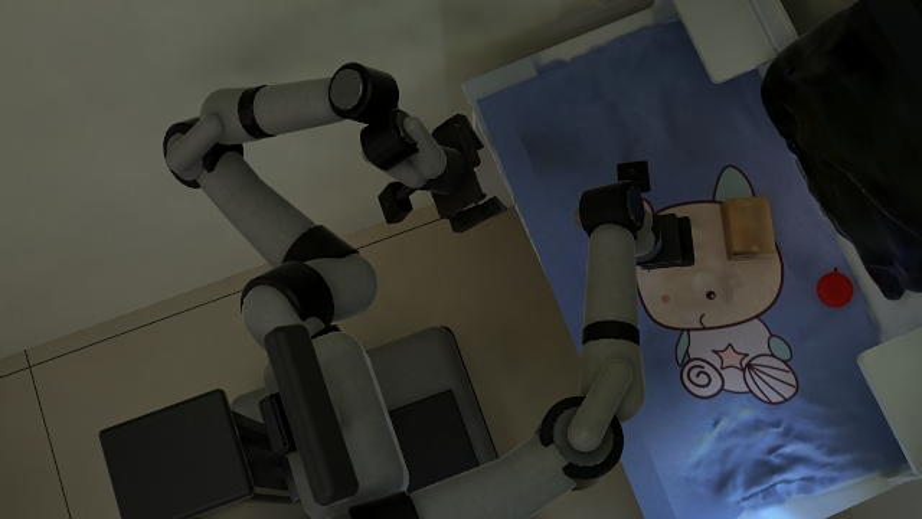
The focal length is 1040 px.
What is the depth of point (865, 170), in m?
1.36
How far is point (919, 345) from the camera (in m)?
1.39
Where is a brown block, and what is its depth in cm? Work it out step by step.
Pixel: (745, 222)
Edge pixels: (743, 197), (751, 259)
Size in pixels = √((751 − 743)² + (259 − 197)²) = 63 px
Real size ≈ 9.1 cm
Depth = focal length × real size / size in pixels = 1040 × 9.1 / 63 = 150.2 cm
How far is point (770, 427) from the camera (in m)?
1.48
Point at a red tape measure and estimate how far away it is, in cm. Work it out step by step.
Pixel: (834, 294)
Edge pixels: (821, 276), (848, 303)
Size in pixels = √((848 − 821)² + (303 − 276)²) = 38 px
Real size ≈ 5.3 cm
Depth = focal length × real size / size in pixels = 1040 × 5.3 / 38 = 145.1 cm
